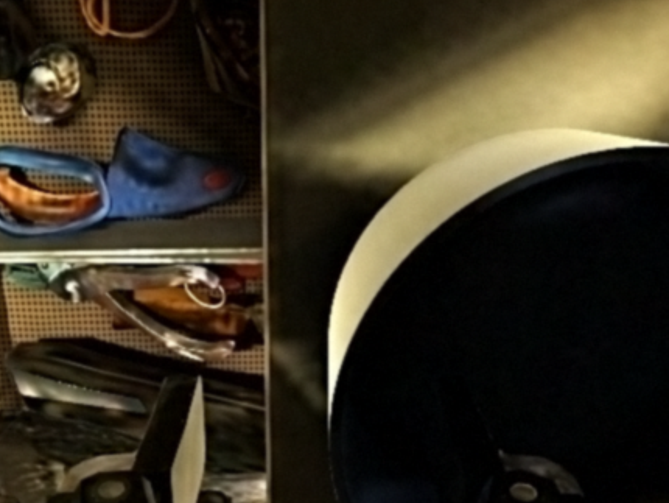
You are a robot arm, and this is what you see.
From this vantage point, how far off is the spot at pixel (271,371)? 8 inches
what depth is the spot at pixel (125,11) at 14 inches
For the spot at pixel (489,89) and the spot at pixel (252,190), which is farther from the camera? the spot at pixel (252,190)
